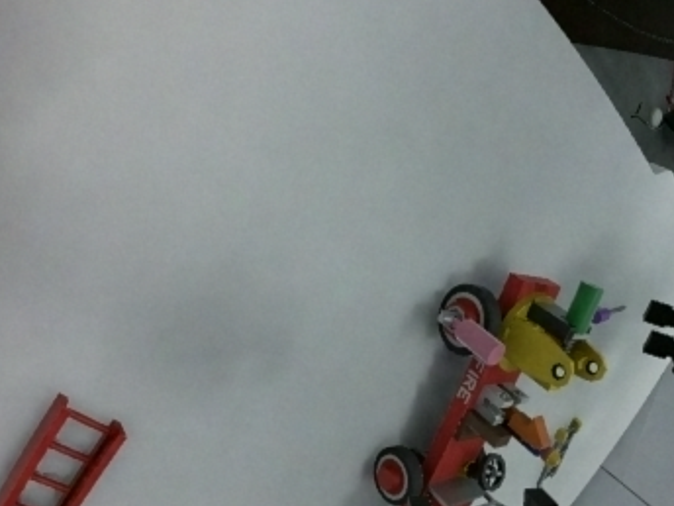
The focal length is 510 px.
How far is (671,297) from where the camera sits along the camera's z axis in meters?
0.60

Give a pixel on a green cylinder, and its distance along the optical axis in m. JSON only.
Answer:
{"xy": [584, 314], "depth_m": 0.292}

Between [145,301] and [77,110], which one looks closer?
[77,110]

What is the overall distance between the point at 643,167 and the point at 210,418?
0.43 m

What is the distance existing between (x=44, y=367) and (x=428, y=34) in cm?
25.7

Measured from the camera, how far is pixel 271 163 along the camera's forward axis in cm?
24.3

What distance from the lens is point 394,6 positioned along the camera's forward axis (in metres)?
0.24

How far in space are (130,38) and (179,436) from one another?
0.21 m

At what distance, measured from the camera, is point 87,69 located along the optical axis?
0.599 ft

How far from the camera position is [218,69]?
0.21m

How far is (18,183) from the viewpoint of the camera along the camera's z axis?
184mm

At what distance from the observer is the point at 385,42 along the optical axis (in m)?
0.24

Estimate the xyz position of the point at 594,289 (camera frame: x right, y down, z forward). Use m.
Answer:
(0.158, 0.019, 0.288)

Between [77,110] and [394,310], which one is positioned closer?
[77,110]

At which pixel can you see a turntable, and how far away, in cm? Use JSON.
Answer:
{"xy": [533, 340], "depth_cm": 29.9}

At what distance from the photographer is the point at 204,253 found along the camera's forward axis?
0.24m

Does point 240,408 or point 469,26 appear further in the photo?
point 240,408

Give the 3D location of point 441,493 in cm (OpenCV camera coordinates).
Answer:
(7.9, 18.1, 35.2)

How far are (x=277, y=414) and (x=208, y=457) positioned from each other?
0.170ft

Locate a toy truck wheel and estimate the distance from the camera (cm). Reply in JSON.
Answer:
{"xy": [404, 465], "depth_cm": 35.4}
